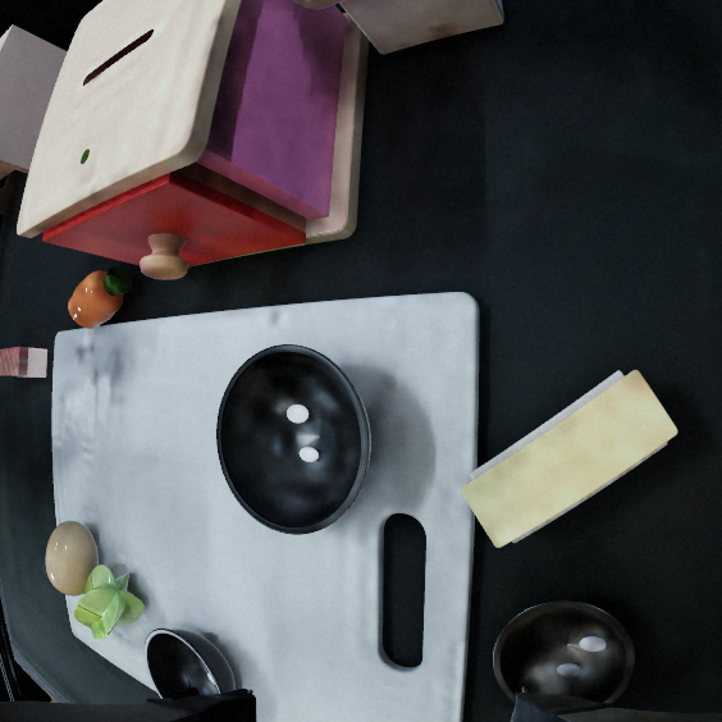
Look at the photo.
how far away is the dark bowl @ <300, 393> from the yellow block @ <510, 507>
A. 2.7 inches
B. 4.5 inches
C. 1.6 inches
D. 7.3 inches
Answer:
B. 4.5 inches
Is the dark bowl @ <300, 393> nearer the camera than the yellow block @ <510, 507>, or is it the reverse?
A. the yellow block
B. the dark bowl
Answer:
A. the yellow block
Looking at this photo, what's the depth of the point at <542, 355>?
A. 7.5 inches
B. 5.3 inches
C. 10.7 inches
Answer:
A. 7.5 inches
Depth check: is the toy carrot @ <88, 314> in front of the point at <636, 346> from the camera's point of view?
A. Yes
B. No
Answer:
B. No
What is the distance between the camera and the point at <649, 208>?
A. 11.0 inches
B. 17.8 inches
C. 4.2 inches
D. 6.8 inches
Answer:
D. 6.8 inches
